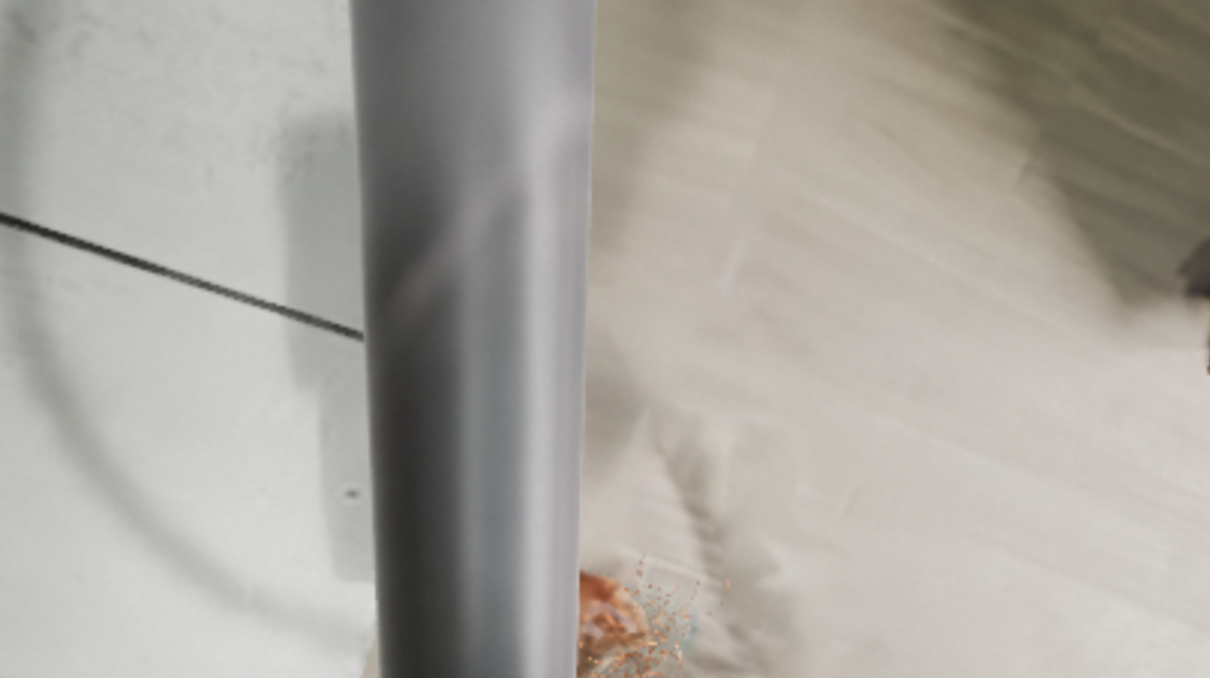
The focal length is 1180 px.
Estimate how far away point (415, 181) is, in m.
0.137
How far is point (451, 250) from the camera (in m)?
0.139
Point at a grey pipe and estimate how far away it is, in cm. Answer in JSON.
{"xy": [442, 82], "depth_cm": 13.2}
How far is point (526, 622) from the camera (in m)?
0.160
